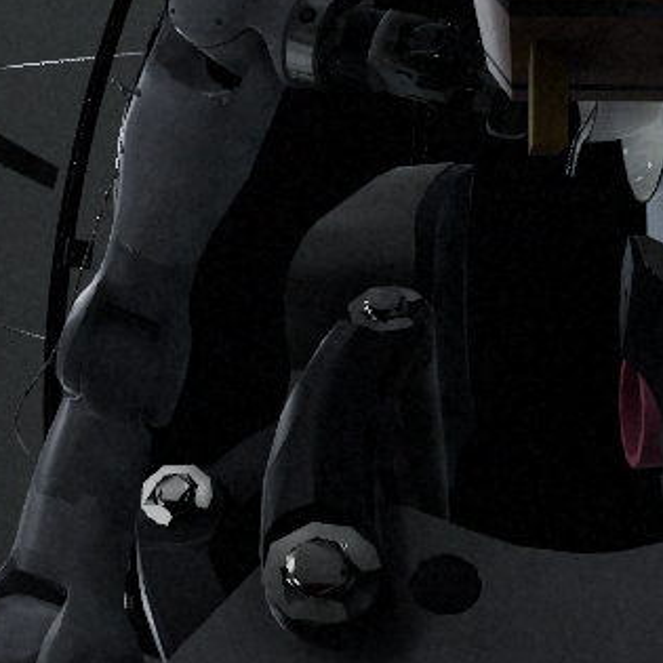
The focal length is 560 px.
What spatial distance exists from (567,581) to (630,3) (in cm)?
9.1

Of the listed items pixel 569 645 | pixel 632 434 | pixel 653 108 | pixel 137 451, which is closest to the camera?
pixel 569 645

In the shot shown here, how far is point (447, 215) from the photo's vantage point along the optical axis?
0.079 meters

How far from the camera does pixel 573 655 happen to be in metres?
0.036

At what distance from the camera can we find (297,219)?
162.4cm

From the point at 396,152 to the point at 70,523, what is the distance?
133.2 cm

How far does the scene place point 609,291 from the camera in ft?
4.565

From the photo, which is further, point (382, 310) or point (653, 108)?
point (653, 108)

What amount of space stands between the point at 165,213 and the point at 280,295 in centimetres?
126.0

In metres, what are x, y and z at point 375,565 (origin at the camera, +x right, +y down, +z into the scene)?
(0.002, 0.018, 0.041)

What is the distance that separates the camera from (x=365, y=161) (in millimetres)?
1528

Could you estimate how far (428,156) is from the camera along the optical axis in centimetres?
113.8

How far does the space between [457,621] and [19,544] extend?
460 mm

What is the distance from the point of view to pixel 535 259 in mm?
1436

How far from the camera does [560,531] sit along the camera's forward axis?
148.1 centimetres

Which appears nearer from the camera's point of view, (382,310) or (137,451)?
(382,310)

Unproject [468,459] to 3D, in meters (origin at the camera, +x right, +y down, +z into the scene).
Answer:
(0.357, 0.371, 1.551)

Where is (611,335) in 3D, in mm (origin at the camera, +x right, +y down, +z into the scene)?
(748, 40, 1417)

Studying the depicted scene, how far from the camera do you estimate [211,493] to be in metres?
0.063

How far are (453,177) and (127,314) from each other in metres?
0.442

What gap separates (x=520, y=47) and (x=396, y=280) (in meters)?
0.078

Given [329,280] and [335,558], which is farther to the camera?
[329,280]

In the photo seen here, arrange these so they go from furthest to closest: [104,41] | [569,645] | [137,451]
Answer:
[104,41] → [137,451] → [569,645]
